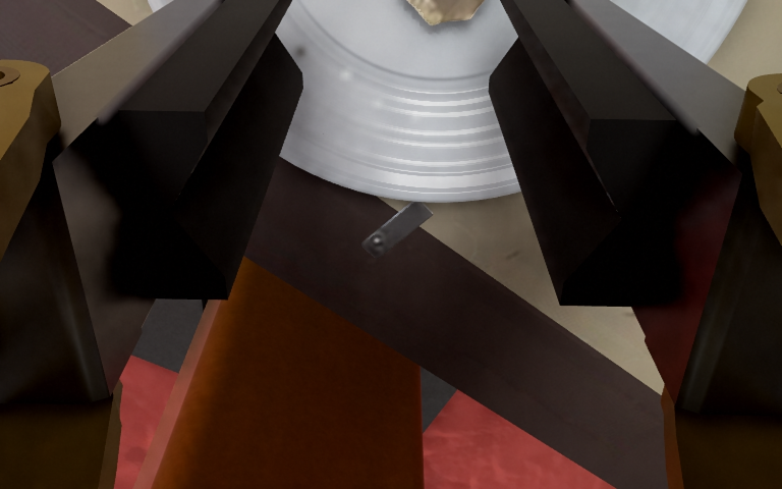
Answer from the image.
the spot at [184, 424] sideways distance from gripper = Left 116 mm.
the spot at [331, 330] sideways distance from gripper = Left 46 mm.
the spot at [206, 371] sideways distance from gripper = Left 114 mm.
vertical fingertip jog to the spot at [184, 424] in wrist frame = Down 252 mm.
